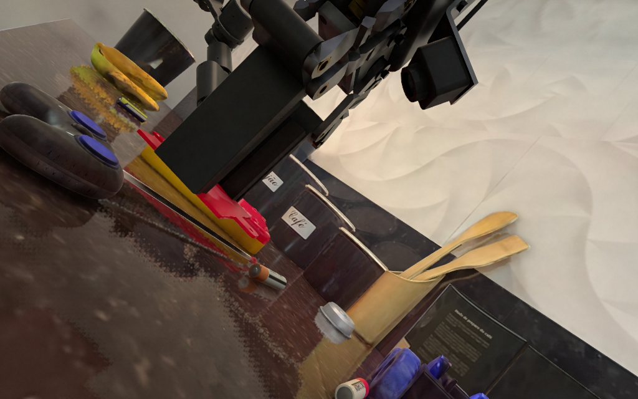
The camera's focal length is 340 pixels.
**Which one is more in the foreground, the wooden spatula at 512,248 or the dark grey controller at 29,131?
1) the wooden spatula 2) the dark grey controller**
2

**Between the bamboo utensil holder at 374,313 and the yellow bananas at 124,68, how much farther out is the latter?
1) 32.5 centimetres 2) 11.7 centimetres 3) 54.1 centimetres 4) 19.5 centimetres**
4

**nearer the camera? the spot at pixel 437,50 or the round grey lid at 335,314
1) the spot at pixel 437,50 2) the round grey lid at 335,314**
1

